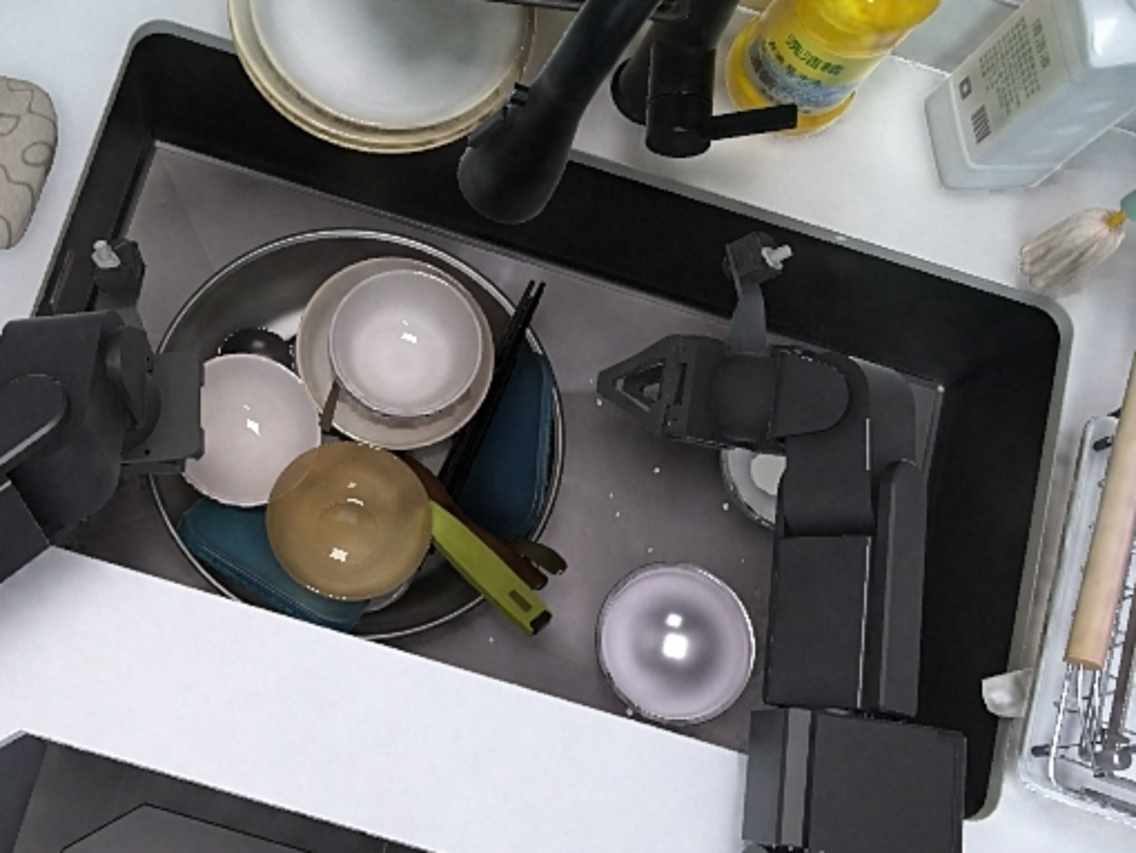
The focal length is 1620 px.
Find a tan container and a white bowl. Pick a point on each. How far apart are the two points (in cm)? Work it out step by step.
Tan container: pixel (344, 522), depth ≈ 117.8 cm
White bowl: pixel (413, 364), depth ≈ 123.6 cm
Offset in the image plane ≈ 12.7 cm
Depth offset = 123.6 − 117.8 = 5.8 cm
Straight-line distance = √(offset in the image plane² + depth offset²) = √(12.7² + 5.8²) = 14.0 cm
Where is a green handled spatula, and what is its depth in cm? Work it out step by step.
Location: (462, 548)
Edges: (432, 518), (543, 629)
Size in the image = √((543 − 432)² + (629 − 518)²) = 157 px
Real size ≈ 11.4 cm
Distance = focal length × real size / size in the image = 1620 × 11.4 / 157 = 117.6 cm
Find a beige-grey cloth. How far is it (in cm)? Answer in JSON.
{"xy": [1, 192], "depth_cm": 104.0}
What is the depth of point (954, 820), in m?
0.91
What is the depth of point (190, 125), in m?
1.26
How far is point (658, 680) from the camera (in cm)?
121.3
